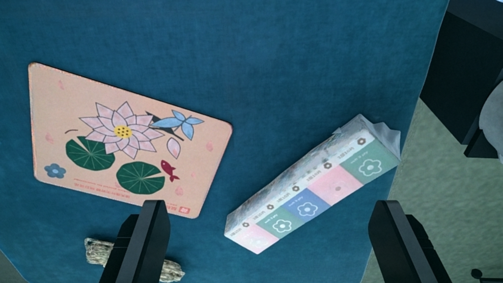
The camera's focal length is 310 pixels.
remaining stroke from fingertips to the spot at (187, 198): 25 centimeters.
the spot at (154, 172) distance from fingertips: 37 centimeters.
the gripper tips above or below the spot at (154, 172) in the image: Below.
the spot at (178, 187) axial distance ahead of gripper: 25 centimeters.
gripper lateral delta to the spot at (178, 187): Left by 12 centimeters.
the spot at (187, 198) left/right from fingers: Left by 11 centimeters.
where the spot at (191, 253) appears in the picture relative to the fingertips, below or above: Below.
